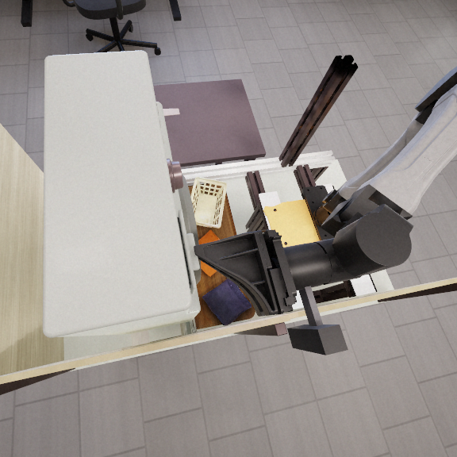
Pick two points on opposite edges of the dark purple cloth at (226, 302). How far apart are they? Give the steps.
Real span ~ 9.7 cm
Edges: (216, 287), (237, 316)
Span in pixels = sqrt((237 - 216)**2 + (316 - 287)**2) = 36 px
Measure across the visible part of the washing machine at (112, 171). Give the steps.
Real span ~ 38.2 cm
Edges: (106, 52), (122, 333)
Span in pixels = sqrt((122 - 106)**2 + (333 - 52)**2) = 281 px
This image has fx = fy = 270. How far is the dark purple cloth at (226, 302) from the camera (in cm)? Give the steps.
Distance = focal length * real span / span in pixels = 270 * 9.7 / 36 = 72.8 cm
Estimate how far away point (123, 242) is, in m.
0.285
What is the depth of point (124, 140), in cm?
33.3
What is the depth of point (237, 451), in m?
1.330
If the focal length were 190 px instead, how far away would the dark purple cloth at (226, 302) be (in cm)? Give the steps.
Distance = focal length * real span / span in pixels = 190 * 9.7 / 36 = 51.2 cm
